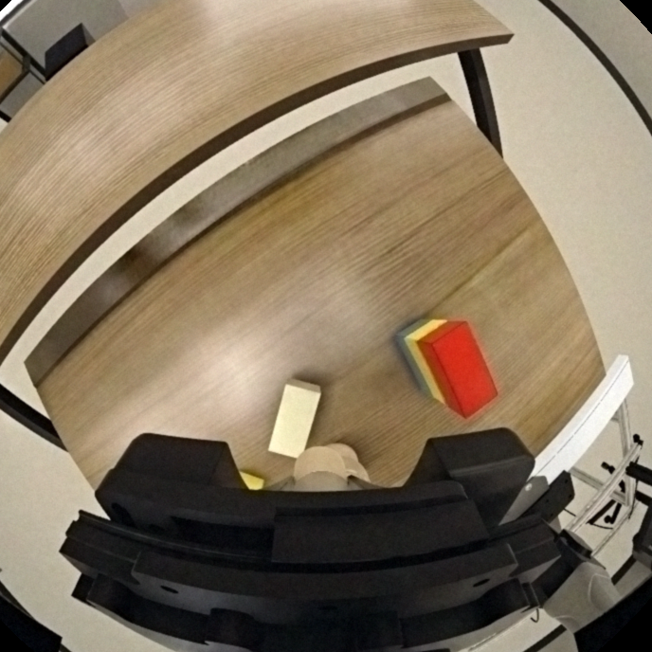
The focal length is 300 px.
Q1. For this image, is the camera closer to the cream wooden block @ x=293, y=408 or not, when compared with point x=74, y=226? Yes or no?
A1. No.

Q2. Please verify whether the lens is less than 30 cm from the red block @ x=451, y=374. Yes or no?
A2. Yes.

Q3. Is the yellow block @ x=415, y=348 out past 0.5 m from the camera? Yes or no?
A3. No.

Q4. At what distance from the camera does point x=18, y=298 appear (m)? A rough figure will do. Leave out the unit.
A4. 0.12

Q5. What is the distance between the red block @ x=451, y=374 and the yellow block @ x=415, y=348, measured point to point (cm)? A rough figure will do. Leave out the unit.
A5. 4

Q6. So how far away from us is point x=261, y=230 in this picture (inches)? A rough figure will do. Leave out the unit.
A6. 10

